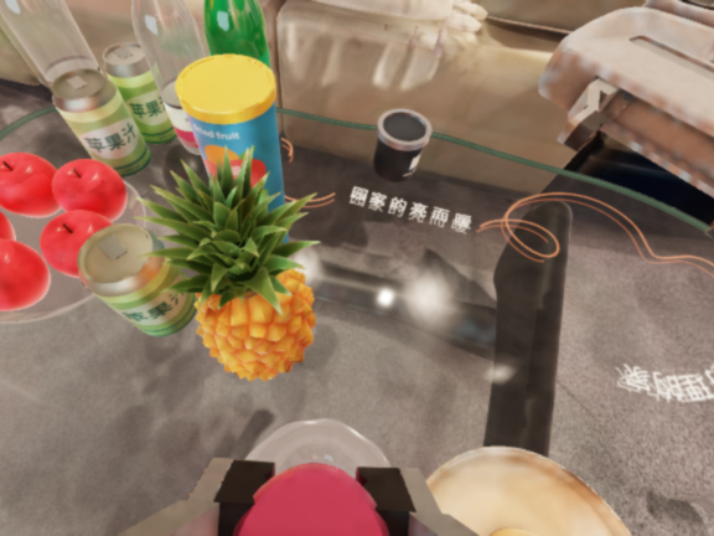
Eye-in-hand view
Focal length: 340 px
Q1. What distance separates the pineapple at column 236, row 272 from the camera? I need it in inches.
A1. 7.7 inches.

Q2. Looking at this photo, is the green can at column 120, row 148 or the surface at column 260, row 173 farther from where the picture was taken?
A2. The green can at column 120, row 148.

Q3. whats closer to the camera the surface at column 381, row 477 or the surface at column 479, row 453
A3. The surface at column 381, row 477.

